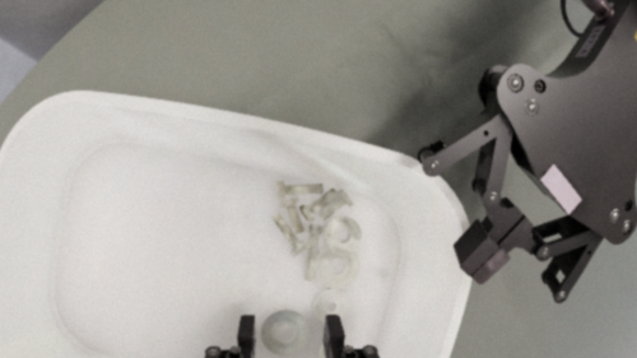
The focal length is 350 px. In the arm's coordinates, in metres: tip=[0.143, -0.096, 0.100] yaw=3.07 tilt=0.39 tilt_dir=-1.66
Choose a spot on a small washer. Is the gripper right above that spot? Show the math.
Small washer: at (336, 284)
Going straight down, the gripper lands at: (288, 321)
Offset right in the image ~ 0.029 m
Offset up in the image ~ 0.021 m
Image right, in the arm's axes = (cos(yaw), sin(yaw)) = (cos(3.07), sin(3.07)) = (-0.997, 0.072)
Image up, in the arm's axes = (-sin(yaw), cos(yaw)) = (-0.072, -0.997)
Move = offset right * image right + offset up * image up = 0.029 * (-0.997, 0.072) + 0.021 * (-0.072, -0.997) = (-0.030, -0.019) m
New position = tip + move = (0.143, -0.096) + (-0.030, -0.019) = (0.113, -0.115) m
Distance to move = sqrt((-0.030)**2 + (-0.019)**2) = 0.036 m
Lined up (within 0.02 m)? 0.036 >= 0.02, so no
